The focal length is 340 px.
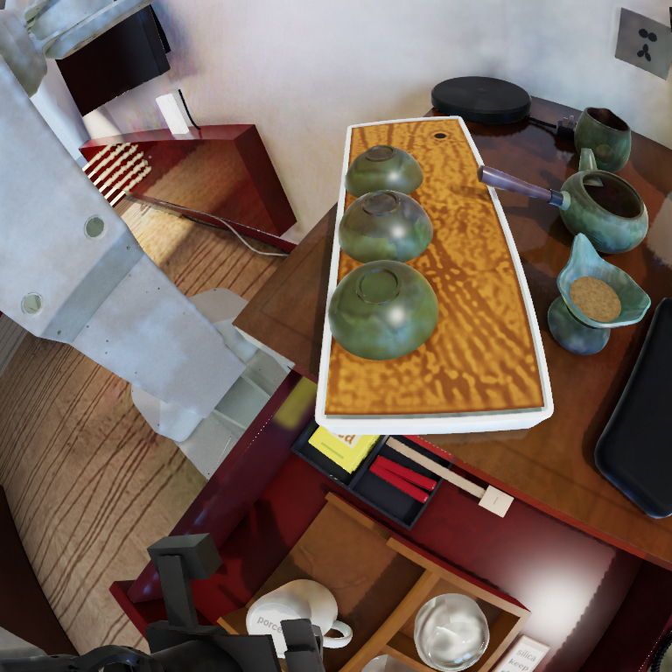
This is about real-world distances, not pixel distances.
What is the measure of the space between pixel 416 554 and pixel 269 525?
192 millimetres

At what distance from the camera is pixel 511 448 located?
0.199m

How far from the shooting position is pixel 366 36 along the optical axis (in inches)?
19.57

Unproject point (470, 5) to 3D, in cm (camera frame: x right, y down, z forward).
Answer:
(22.4, -55.0, 33.8)

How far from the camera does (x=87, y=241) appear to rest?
0.313 metres

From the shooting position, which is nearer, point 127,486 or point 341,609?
point 341,609

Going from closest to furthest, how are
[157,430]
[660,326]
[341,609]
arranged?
[660,326], [341,609], [157,430]

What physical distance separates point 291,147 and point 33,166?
0.856 m

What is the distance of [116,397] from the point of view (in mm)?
1402

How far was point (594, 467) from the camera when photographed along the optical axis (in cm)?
17.4

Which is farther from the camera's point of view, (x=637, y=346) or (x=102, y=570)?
(x=102, y=570)

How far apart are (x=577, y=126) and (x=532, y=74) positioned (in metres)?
0.211

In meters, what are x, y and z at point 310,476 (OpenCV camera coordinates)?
(-0.032, 0.175, 0.396)

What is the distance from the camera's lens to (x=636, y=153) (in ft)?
1.012

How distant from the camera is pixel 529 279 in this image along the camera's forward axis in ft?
0.842

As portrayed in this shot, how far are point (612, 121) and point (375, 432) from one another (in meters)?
0.489

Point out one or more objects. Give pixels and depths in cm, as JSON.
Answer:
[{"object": "green tea cup", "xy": [380, 217], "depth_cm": 24.8}, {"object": "green tea strainer stand", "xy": [582, 314], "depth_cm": 17.1}, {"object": "green teapot", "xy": [622, 229], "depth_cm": 20.2}, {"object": "clear glass", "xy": [450, 643], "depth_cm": 20.1}]

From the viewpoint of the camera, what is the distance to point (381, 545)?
331 mm
